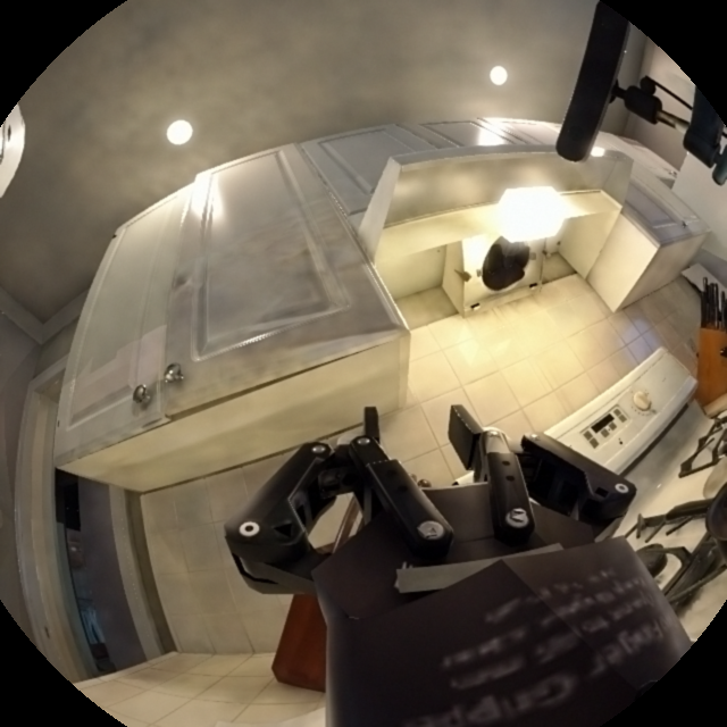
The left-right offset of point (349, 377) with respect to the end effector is 5cm left.
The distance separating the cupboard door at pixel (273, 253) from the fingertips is 45cm.
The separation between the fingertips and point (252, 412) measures 35cm.
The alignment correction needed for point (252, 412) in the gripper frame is 20cm left and 12cm down.
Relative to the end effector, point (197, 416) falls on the left.
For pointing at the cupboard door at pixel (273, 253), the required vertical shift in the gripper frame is up.
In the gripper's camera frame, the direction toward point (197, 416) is down.
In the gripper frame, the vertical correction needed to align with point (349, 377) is 7cm down.
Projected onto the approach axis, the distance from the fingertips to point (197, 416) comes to 22cm.
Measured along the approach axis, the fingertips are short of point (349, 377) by 29cm.
